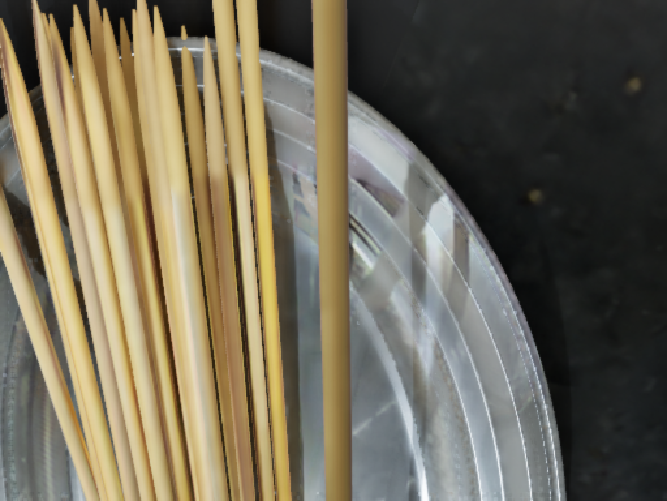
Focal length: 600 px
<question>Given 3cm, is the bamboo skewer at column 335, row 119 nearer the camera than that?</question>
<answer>No.</answer>
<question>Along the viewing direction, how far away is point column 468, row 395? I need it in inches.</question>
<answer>6.9in.</answer>
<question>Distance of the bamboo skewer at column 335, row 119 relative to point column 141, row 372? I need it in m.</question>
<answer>0.108m.</answer>
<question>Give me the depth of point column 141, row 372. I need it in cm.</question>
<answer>15.7cm.</answer>
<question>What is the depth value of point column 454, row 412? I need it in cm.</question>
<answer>18.1cm.</answer>
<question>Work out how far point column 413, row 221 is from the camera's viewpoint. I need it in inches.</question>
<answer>6.1in.</answer>
